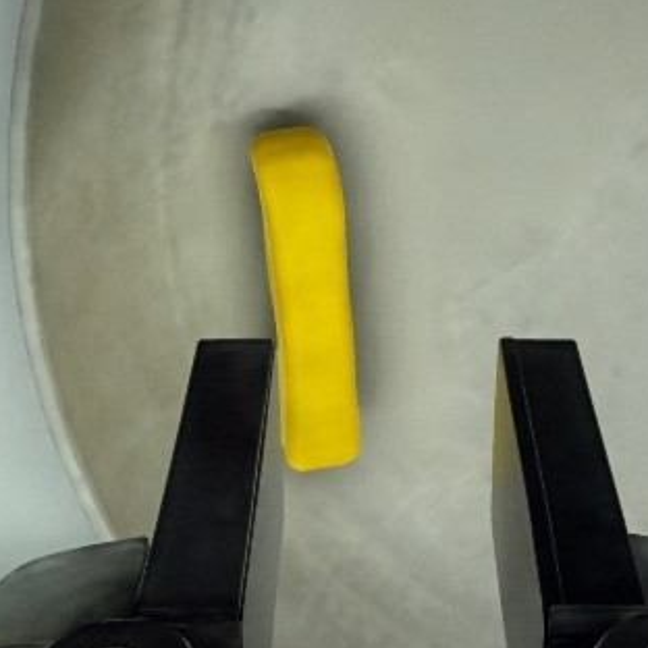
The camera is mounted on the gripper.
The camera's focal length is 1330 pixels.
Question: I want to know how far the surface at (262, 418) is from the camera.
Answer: In this image, the depth of the surface at (262, 418) is roughly 109 mm.

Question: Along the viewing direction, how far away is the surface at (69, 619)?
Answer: Measured from the camera, the surface at (69, 619) is 92 mm away.

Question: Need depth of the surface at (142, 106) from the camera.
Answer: The camera sees the surface at (142, 106) at a depth of 182 mm.

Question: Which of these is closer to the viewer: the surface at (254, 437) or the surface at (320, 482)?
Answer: The nearer to the camera, of the surface at (254, 437) and the surface at (320, 482), is the surface at (254, 437).

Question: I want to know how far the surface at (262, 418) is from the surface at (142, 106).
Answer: The Euclidean distance from the surface at (262, 418) to the surface at (142, 106) measures 84 mm.

